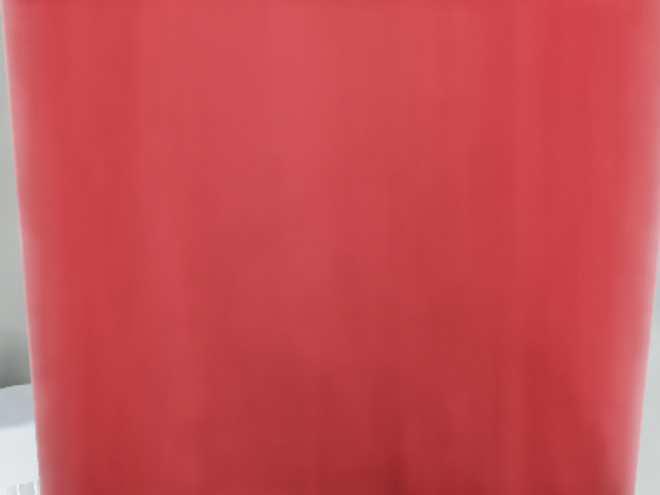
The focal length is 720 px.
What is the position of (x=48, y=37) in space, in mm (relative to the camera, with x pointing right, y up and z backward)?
(-20, 15, -51)

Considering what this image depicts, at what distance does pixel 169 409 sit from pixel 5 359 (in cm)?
20.6

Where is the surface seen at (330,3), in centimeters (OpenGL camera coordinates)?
(0.0, 1.4, -4.3)

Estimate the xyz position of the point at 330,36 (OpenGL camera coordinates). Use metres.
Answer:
(0.000, 0.013, -0.043)

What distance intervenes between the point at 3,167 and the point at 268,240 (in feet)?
0.663

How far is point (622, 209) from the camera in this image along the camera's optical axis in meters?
0.053

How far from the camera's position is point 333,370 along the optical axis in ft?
0.155

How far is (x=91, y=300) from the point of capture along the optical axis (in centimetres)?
5.2

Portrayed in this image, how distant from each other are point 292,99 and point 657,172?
31 millimetres

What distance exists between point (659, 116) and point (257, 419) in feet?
0.124

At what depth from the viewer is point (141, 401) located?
2.02 inches

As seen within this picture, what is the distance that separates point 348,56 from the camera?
1.71 inches

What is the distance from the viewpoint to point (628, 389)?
59 millimetres

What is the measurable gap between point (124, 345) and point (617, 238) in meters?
0.037

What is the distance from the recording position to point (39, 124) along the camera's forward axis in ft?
0.176

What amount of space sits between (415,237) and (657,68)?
2.4cm

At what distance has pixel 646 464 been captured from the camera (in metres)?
0.506

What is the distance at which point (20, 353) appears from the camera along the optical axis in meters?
0.235
